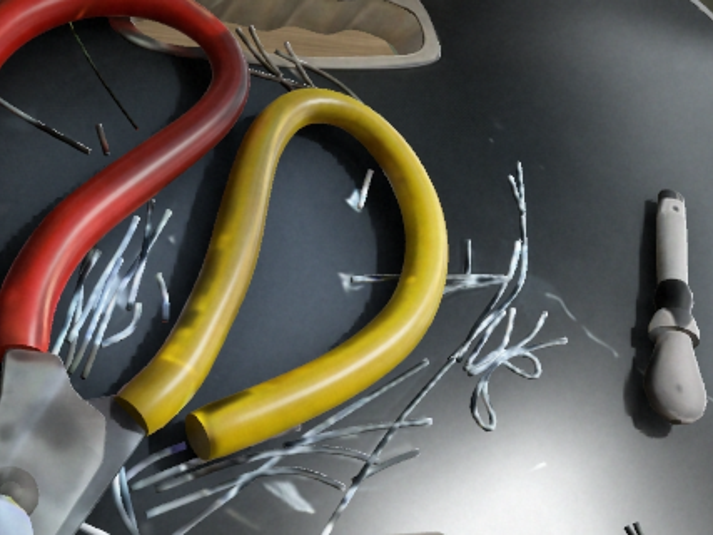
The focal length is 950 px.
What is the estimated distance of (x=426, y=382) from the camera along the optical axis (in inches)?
9.14

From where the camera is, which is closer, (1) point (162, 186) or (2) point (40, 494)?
(2) point (40, 494)

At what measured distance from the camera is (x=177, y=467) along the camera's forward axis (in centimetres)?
19.2

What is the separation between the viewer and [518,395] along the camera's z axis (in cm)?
24.2

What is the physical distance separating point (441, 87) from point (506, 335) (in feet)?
0.279

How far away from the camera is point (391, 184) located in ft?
0.832

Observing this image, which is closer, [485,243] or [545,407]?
[545,407]

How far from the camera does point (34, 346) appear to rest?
183mm

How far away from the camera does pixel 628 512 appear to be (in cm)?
23.8

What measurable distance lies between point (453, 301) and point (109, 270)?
0.090m

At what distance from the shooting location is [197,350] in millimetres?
197

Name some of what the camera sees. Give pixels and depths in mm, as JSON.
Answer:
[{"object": "white string", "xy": [478, 330], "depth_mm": 245}]

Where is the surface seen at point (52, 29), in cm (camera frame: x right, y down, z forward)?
(-7.6, -6.0, 23.8)

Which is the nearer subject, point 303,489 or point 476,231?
point 303,489

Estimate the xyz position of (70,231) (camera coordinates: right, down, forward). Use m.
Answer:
(-0.059, -0.007, 0.198)

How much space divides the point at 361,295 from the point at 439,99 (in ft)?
0.262

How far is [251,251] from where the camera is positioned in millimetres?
215

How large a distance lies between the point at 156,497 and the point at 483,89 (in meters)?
0.169
